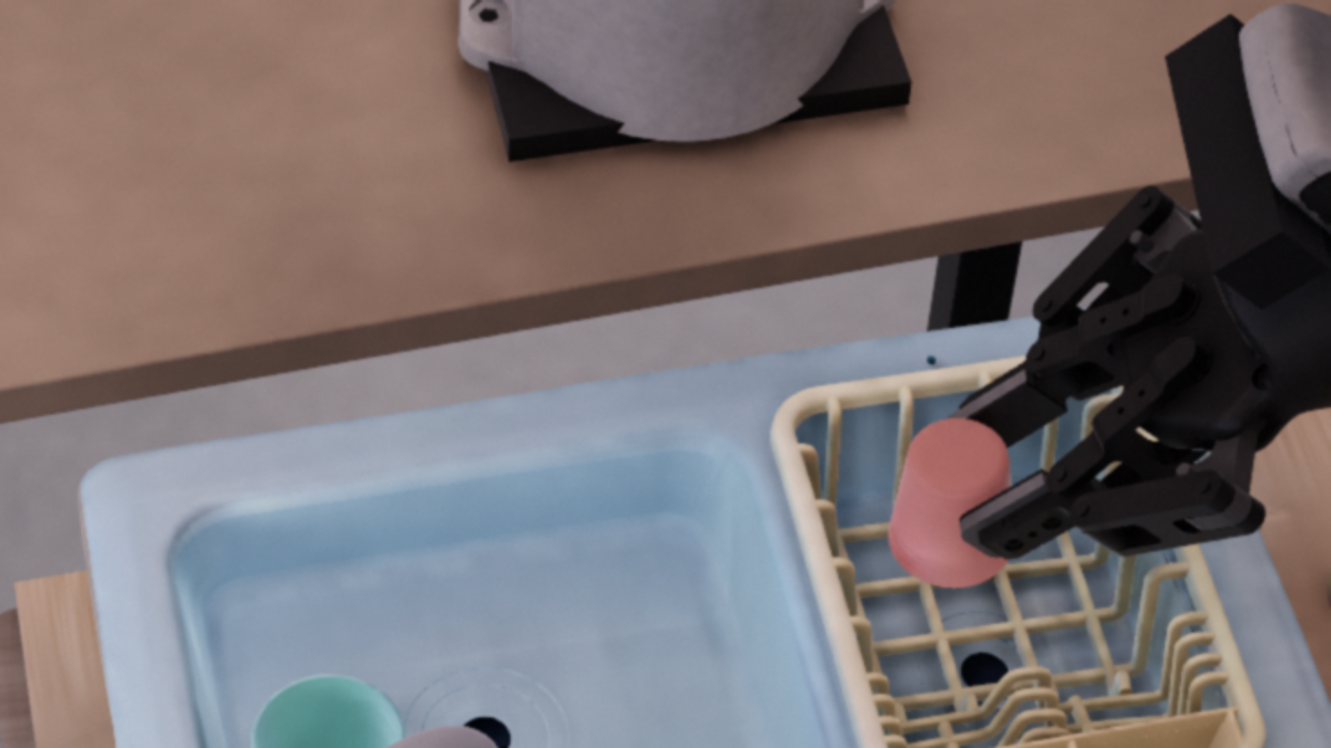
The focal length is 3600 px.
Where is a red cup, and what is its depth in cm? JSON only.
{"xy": [935, 458], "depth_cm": 120.7}
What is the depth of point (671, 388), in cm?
127.4
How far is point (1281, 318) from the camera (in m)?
1.114
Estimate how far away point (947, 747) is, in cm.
122.1
